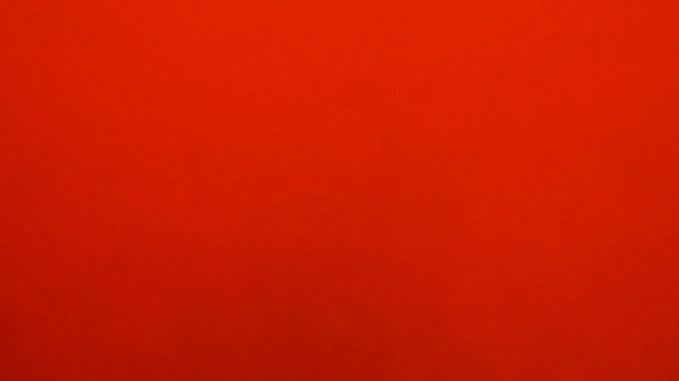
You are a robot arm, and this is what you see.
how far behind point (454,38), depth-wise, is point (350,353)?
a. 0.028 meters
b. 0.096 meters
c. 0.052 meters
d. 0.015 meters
a. 0.028 meters

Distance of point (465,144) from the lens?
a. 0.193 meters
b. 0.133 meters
b. 0.133 meters

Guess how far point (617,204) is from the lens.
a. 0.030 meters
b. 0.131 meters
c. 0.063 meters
b. 0.131 meters

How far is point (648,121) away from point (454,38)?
0.016 meters

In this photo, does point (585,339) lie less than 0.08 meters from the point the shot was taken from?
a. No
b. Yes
a. No

